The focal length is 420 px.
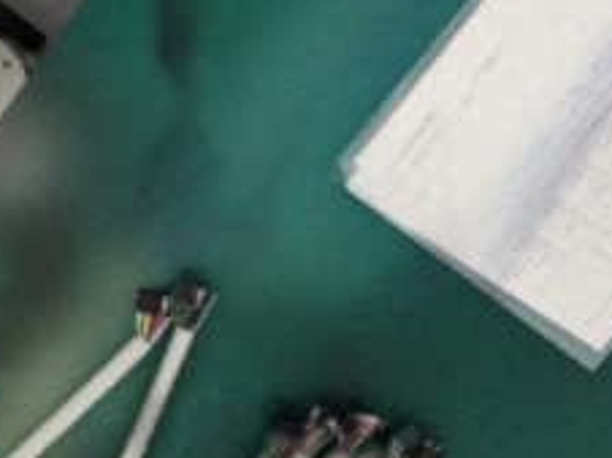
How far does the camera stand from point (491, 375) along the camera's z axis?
347 millimetres

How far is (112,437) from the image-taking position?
0.271 metres

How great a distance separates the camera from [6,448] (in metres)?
0.249

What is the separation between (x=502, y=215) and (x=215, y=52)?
20.9cm

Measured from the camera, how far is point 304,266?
0.944 feet

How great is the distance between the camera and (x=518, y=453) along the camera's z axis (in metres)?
0.367

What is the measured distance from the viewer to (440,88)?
28.6cm

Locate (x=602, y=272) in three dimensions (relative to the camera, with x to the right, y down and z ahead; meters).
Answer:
(0.174, 0.022, 0.349)

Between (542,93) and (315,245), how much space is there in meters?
0.166

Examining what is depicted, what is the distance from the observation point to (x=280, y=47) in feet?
0.827

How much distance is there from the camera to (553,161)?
320mm

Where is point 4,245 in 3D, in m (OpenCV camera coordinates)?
(-0.191, 0.011, 0.220)
